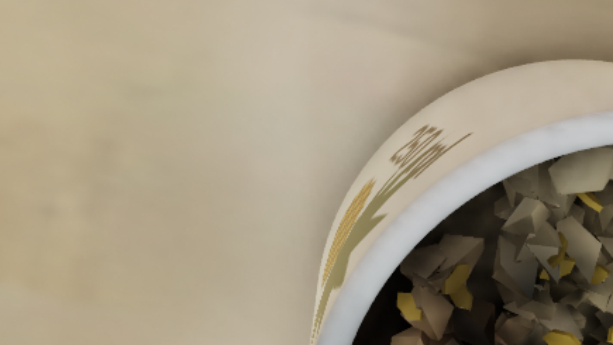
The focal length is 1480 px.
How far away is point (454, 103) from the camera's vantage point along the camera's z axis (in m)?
0.206

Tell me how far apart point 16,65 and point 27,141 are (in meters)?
0.011

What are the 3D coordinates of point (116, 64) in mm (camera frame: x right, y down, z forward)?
(-28, -16, 220)

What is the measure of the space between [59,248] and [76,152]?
0.015m

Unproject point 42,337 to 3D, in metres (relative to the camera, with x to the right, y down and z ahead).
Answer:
(-0.040, 0.025, 0.229)

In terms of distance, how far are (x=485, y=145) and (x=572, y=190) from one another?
0.014m

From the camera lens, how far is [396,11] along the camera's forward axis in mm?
219

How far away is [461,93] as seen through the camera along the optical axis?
8.30 inches

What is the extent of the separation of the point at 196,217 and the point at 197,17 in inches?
1.19

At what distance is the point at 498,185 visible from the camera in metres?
0.184

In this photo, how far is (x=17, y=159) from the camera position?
0.730ft

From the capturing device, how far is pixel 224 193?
0.224m

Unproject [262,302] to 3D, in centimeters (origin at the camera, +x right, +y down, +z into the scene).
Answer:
(-0.7, 2.0, 22.8)

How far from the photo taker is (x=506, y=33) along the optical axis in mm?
220

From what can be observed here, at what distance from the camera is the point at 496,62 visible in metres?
0.221

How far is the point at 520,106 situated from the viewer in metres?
0.184
